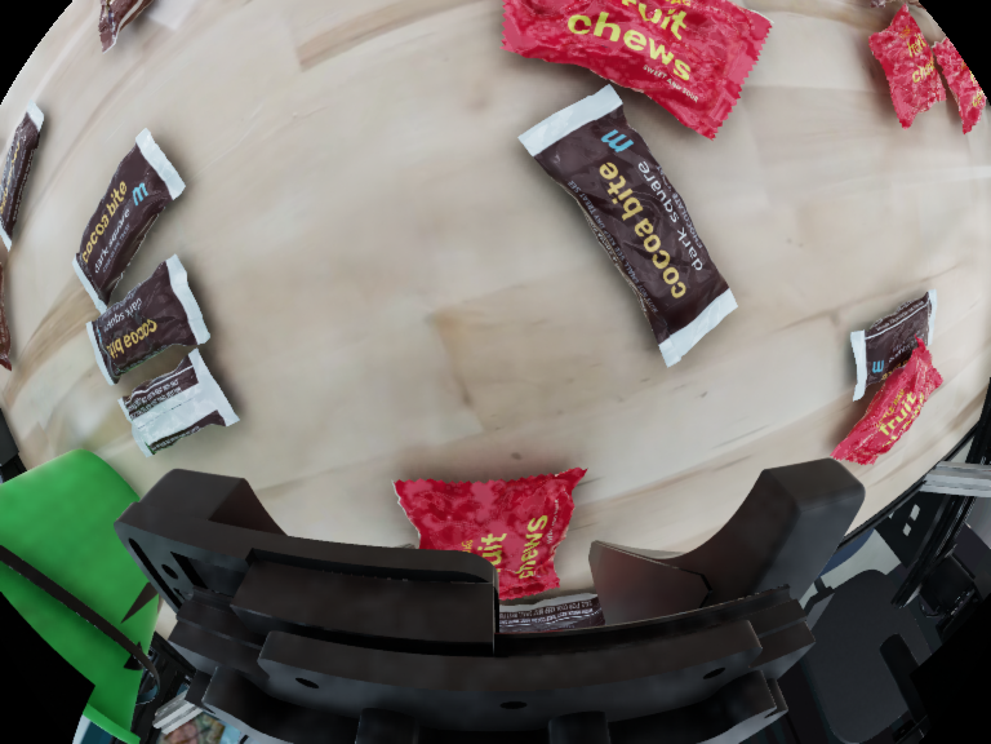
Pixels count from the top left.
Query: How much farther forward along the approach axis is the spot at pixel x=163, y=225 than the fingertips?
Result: 6 millimetres
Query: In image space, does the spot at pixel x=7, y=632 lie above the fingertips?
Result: no
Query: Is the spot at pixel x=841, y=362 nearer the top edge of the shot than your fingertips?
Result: yes
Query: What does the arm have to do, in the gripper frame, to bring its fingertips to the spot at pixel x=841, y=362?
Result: 153 millimetres right, 83 millimetres up, 10 millimetres forward
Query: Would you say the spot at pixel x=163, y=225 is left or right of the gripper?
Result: left
